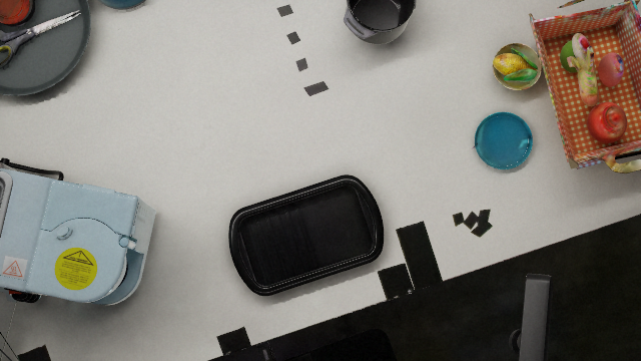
Q: is the black baking tray near 277,254 thinner than 0.74 feet across
(Y/N)
A: Y
Q: Before I pick it up, is the teal plate near 497,131 wider than 0.2 feet? (Y/N)
A: Y
